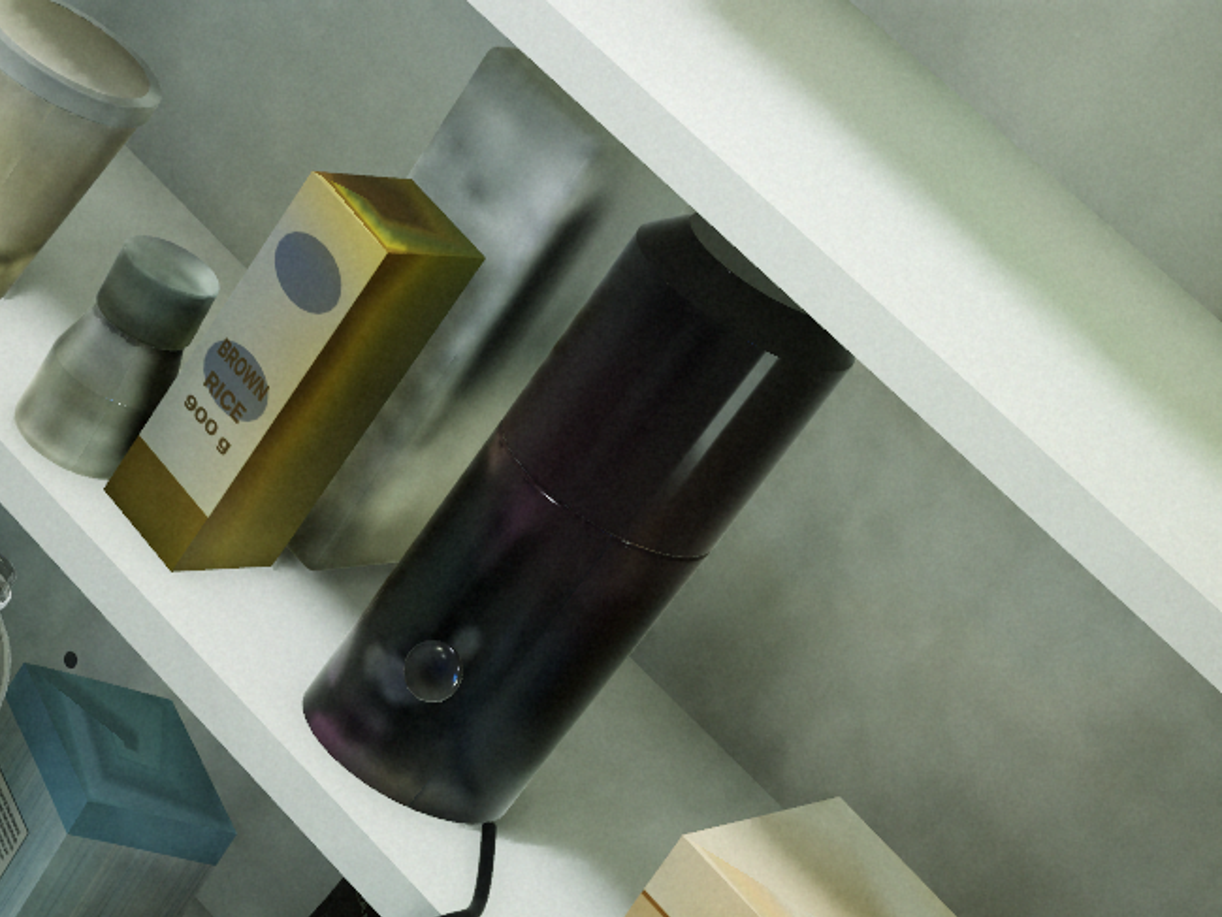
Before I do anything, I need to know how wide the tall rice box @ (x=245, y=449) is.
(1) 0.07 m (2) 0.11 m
(1)
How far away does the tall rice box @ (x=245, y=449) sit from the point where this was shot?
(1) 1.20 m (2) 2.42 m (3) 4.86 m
(1)
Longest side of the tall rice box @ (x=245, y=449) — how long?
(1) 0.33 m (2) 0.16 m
(2)
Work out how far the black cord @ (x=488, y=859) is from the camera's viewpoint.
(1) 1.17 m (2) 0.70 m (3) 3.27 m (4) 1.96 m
(1)
